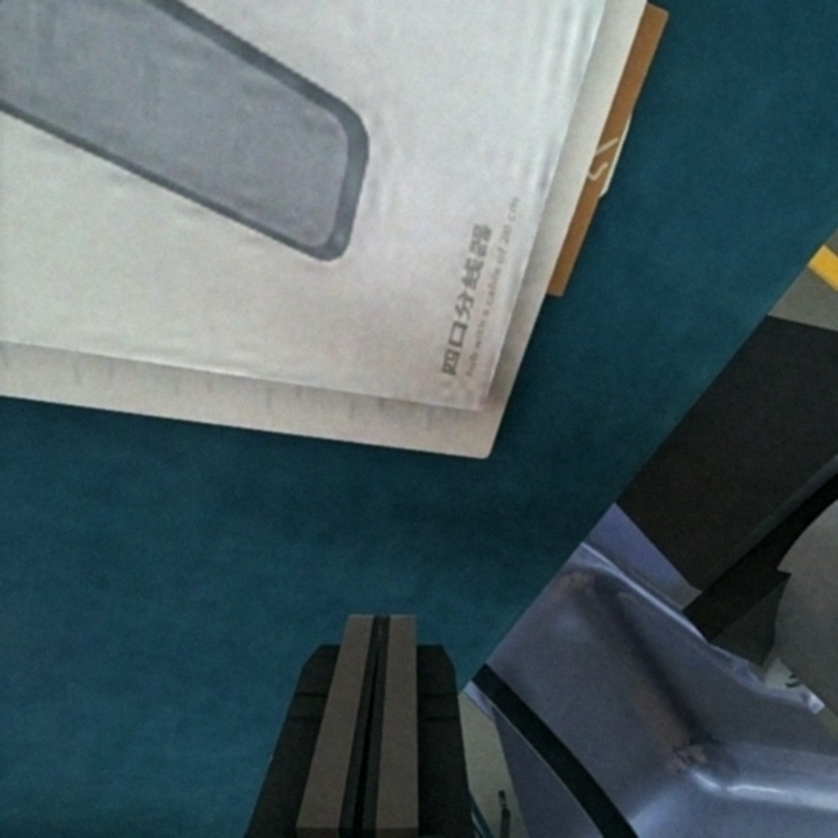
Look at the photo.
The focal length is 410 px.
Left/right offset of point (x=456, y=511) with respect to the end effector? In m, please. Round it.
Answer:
right by 0.02
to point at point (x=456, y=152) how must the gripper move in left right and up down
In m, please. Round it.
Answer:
right by 0.01 / up by 0.10
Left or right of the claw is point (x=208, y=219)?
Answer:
left
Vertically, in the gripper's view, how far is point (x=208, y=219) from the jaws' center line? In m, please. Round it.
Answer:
up by 0.09
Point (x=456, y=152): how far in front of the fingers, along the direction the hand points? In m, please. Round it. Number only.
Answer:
0.03
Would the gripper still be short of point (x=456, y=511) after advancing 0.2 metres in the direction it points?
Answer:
no
